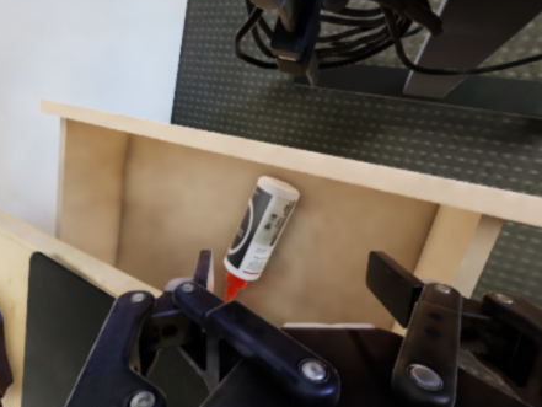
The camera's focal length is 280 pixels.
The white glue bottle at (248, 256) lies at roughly 10.8 inches from the camera.
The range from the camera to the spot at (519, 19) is 12.7 inches.
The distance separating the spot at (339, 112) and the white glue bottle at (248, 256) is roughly 26.9 inches.
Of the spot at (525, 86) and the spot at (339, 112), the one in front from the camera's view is the spot at (525, 86).
